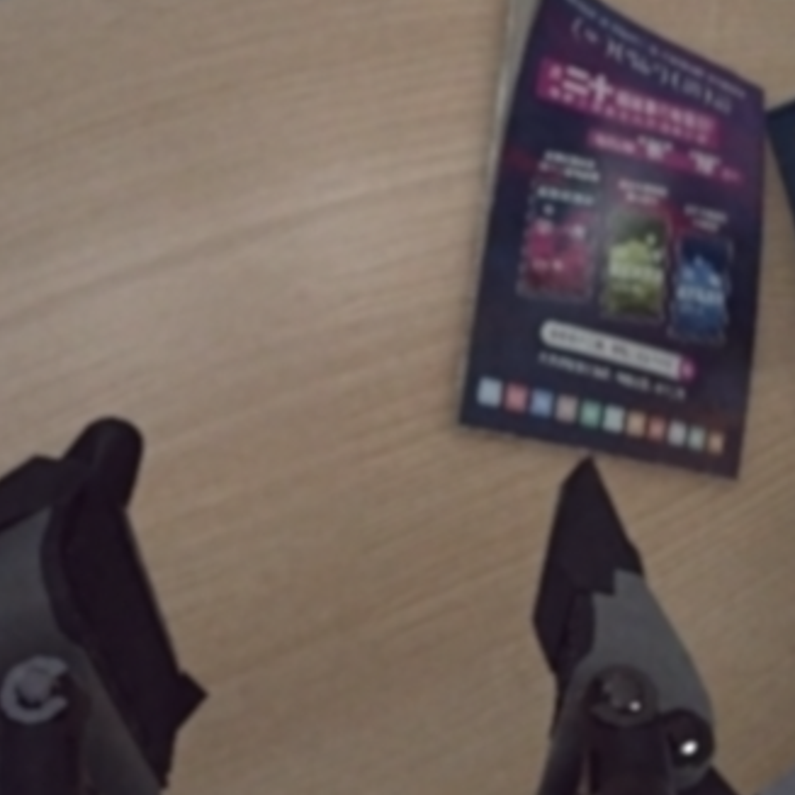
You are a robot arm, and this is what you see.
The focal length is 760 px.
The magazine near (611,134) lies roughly 0.337 metres from the fingertips.
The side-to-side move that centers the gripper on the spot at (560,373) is 0.107 metres right.
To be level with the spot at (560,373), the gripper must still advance 0.211 metres.
